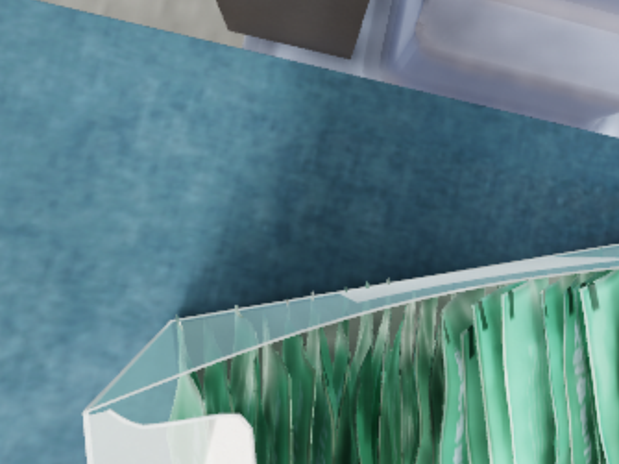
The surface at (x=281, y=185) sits 0.22 meters from the camera.
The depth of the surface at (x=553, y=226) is 0.22 meters.
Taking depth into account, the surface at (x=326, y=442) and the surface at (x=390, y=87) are 0.15 meters apart.
